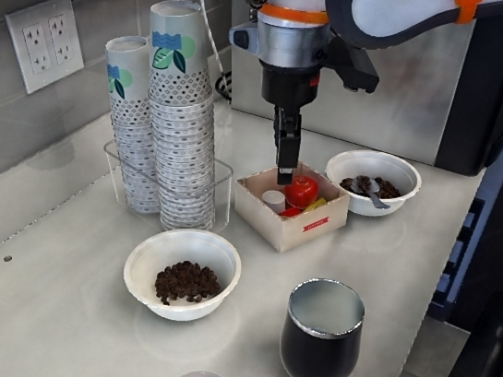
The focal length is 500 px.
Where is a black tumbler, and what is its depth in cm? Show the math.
Location: (323, 358)
Opposite edges: (282, 326), (360, 342)
Span in the image = sqrt((360 - 282)^2 + (342 - 326)^2) = 80 px
Actual span ≈ 8.3 cm
Depth = focal length * actual span / span in the image = 500 * 8.3 / 80 = 51.9 cm
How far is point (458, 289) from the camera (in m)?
1.62
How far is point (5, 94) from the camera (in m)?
0.70
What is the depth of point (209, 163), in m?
0.71
